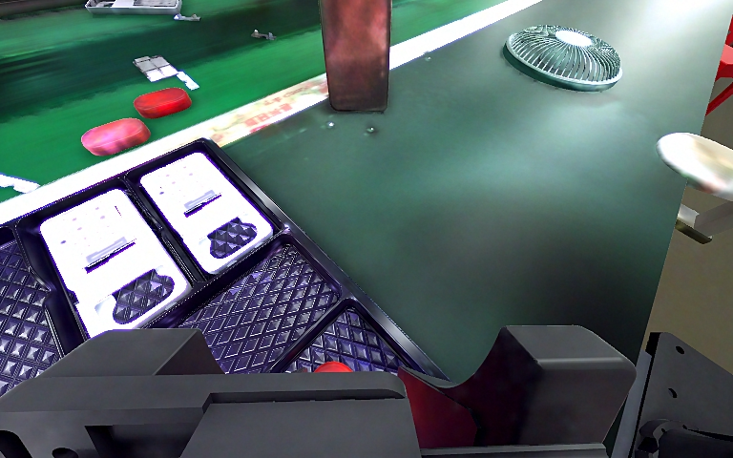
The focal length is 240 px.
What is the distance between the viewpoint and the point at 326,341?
17.6cm

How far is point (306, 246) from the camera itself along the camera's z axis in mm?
199

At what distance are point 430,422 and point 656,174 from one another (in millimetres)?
438

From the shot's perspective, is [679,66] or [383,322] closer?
[383,322]

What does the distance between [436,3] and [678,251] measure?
169.1 centimetres

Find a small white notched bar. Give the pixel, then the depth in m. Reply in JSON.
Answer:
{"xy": [21, 186], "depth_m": 0.222}

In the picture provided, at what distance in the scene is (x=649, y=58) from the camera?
0.51m

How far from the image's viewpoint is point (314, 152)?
28.5 cm

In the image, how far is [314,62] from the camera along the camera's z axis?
1.295ft

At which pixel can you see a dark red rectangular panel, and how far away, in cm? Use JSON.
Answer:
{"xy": [348, 84], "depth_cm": 30.7}

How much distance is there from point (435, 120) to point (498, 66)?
0.764ft

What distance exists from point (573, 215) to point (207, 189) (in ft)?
1.25

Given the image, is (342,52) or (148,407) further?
(342,52)

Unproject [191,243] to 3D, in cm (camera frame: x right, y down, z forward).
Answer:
(-14.7, 1.2, 19.9)

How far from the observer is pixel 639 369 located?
0.606ft

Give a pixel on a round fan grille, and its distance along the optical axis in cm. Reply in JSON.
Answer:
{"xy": [576, 45], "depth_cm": 41.5}

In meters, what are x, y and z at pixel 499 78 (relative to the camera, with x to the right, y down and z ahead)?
(0.233, -0.263, 0.414)

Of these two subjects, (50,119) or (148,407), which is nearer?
(148,407)

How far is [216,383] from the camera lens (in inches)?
1.40

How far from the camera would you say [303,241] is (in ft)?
0.66
